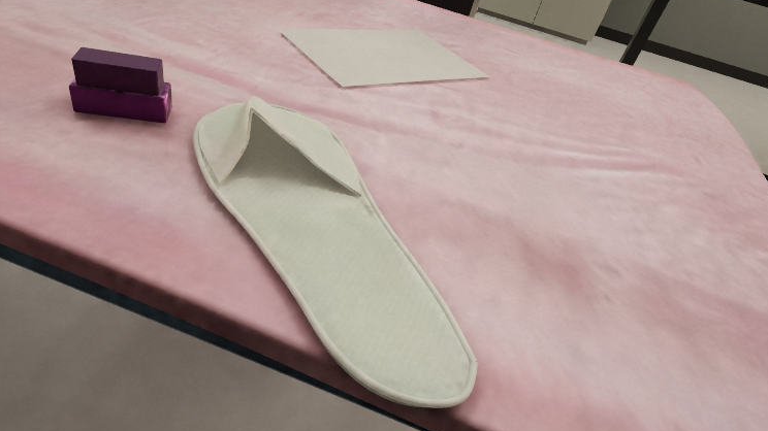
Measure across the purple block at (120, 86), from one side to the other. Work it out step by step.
Physical span ≈ 4.6 cm
Edge pixels: (117, 117), (125, 53)
Span in pixels = √((125 − 117)² + (117 − 53)²) = 64 px
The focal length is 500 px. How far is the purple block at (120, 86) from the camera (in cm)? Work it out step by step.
Depth = focal length × physical span ÷ span in pixels = 500 × 4.6 ÷ 64 = 35.9 cm
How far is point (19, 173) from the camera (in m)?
0.306
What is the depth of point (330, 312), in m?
0.264
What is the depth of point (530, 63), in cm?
67.9
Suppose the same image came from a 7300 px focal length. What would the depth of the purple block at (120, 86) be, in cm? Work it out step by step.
Depth = focal length × physical span ÷ span in pixels = 7300 × 4.6 ÷ 64 = 524.7 cm
